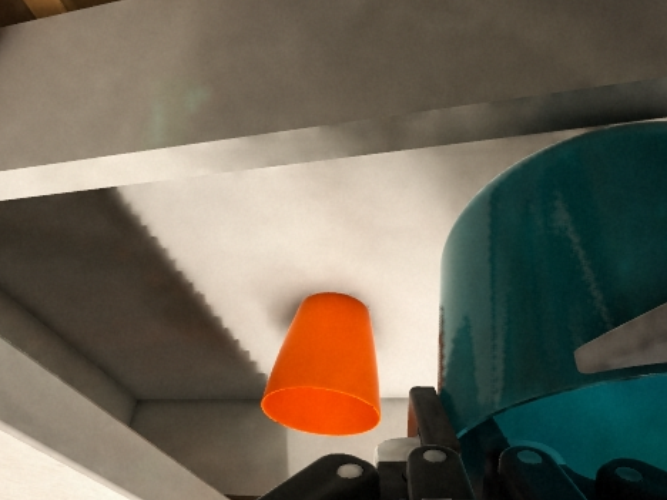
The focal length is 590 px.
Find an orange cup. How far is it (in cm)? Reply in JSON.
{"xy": [334, 341], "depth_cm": 37.7}
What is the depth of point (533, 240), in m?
0.14
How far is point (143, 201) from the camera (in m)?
0.35
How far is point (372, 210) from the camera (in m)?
0.34
